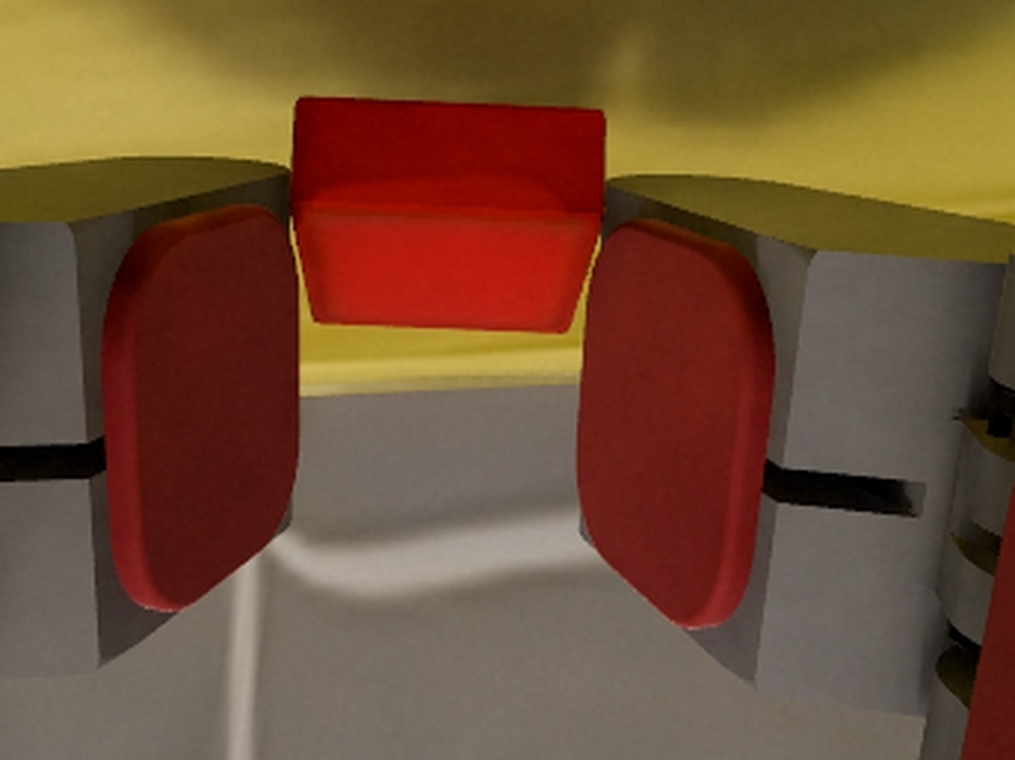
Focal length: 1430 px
For a two-finger grasp, how wide is the small red cube? A rough figure will do. Reply in plain English.
Answer: To grasp the small red cube, the gripper must open about 3 cm.
how far away is the small red cube from the camera in this shot
A rough figure will do. Reply in plain English.
Answer: The range from the camera to the small red cube is 13 cm.
